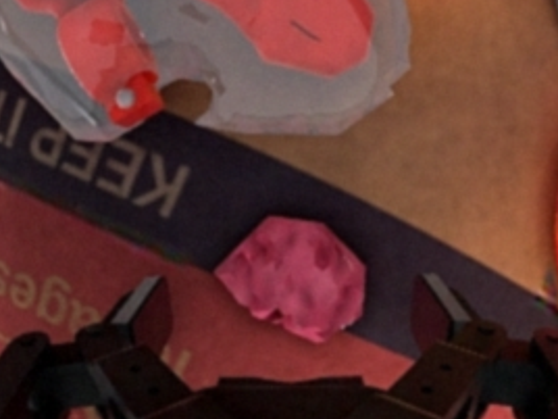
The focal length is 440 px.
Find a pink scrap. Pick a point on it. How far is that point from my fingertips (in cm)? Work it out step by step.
Where the fingertips would meet: pixel (291, 294), depth ≈ 15.6 cm
Pink scrap: pixel (282, 263), depth ≈ 16.8 cm
Ahead = object depth − fingertip depth = 16.8 − 15.6 = 1.2 cm
Right of the fingertips ≈ -0.3 cm
Down from the fingertips ≈ -1.1 cm
Straight-line distance = √(ahead² + right² + down²) = √(1.2² + (-0.3)² + (-1.1)²) = 1.7 cm
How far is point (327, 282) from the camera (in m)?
0.169
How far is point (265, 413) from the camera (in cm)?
8.0
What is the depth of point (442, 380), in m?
0.077
